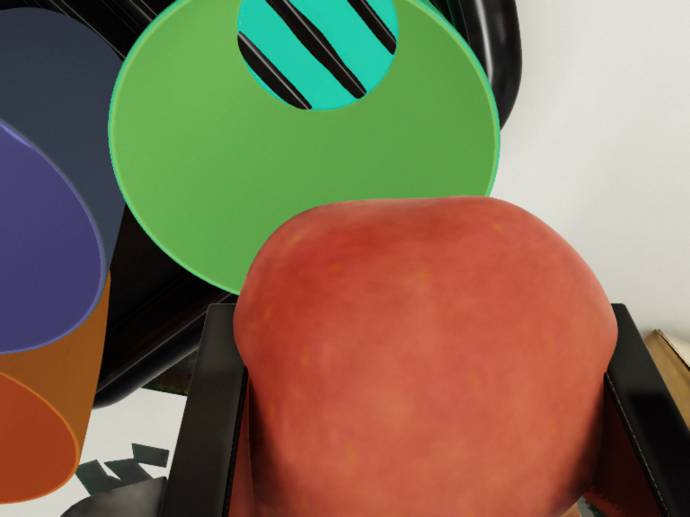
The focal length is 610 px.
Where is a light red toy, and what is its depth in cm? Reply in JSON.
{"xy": [407, 352], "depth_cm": 6.5}
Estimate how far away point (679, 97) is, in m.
0.201
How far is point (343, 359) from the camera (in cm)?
6.5
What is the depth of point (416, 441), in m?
0.064
